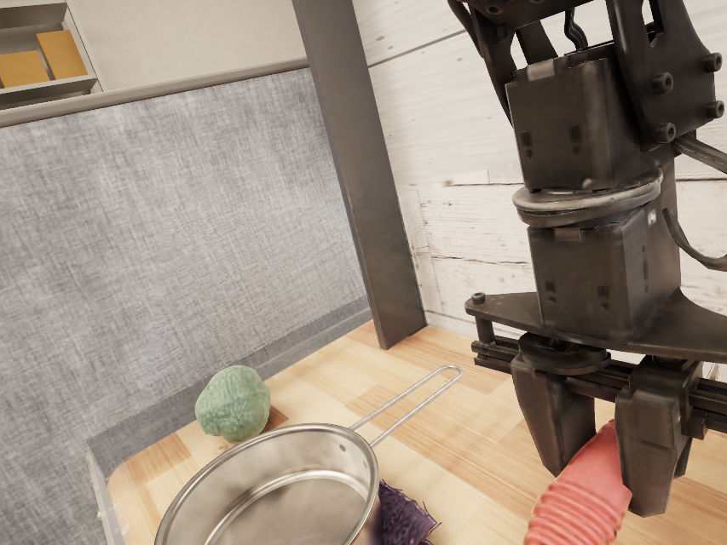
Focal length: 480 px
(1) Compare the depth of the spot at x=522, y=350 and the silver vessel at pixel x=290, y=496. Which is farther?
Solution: silver vessel at pixel x=290, y=496
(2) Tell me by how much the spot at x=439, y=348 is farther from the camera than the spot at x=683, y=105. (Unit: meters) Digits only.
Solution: 0.243
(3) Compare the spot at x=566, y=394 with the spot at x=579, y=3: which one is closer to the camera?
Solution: spot at x=579, y=3
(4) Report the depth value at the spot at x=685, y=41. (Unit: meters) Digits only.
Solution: 0.117
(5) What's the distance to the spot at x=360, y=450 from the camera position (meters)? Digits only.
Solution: 0.226
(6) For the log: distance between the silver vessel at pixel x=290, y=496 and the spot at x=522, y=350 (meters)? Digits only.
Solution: 0.152
